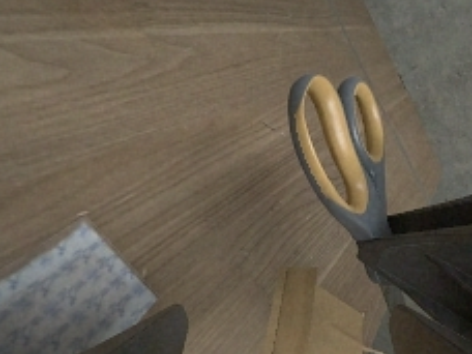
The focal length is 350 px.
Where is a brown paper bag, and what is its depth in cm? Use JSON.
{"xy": [299, 321], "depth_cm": 30.1}
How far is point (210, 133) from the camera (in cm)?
32.1
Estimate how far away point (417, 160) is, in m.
0.761
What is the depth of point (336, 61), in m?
0.593
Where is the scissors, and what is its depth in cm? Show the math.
Position in the image: (328, 102)
Opposite edges: (327, 78), (354, 239)
Size in pixels = √((354 − 327)² + (239 − 78)²) = 163 px
Physical size ≈ 8.0 cm
Depth = focal length × physical size / size in pixels = 350 × 8.0 / 163 = 17.2 cm
